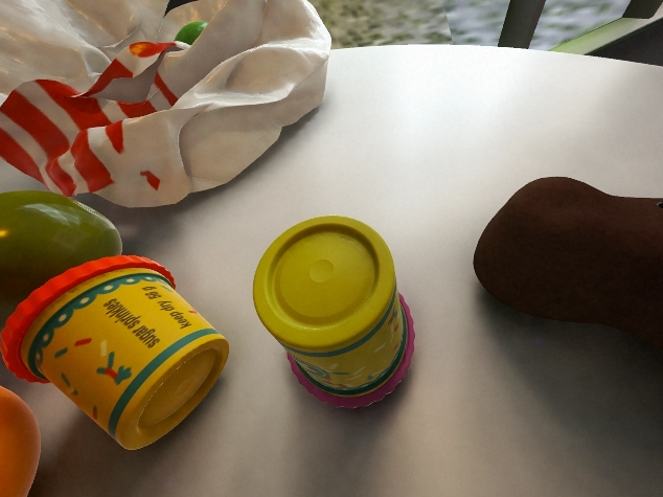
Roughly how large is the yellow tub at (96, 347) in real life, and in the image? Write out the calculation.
Real size ~ 6.1 cm
Edges: (65, 292), (188, 414)
Apparent size = sqrt((188 - 65)**2 + (414 - 292)**2) = 173 px
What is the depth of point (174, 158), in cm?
15.8
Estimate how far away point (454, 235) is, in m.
0.120
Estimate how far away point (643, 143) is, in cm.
13.5
